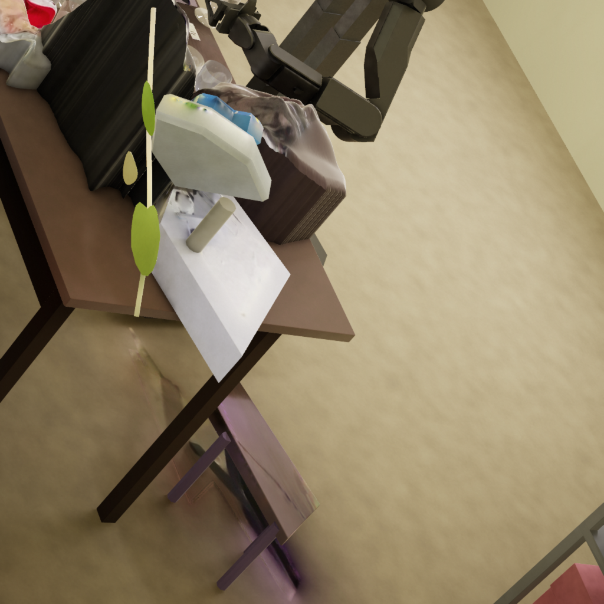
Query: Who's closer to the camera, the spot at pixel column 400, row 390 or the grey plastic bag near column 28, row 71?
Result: The grey plastic bag near column 28, row 71
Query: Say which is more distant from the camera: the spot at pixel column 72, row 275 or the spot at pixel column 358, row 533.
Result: The spot at pixel column 358, row 533
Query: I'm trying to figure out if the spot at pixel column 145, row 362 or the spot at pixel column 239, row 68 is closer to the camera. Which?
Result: The spot at pixel column 145, row 362
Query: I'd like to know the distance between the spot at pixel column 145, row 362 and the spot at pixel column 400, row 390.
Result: 3.0 feet
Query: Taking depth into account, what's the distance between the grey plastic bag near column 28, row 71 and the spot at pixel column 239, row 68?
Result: 7.3 feet
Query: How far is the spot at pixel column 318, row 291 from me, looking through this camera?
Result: 15.6 feet
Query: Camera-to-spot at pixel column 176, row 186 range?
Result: 14.7 feet
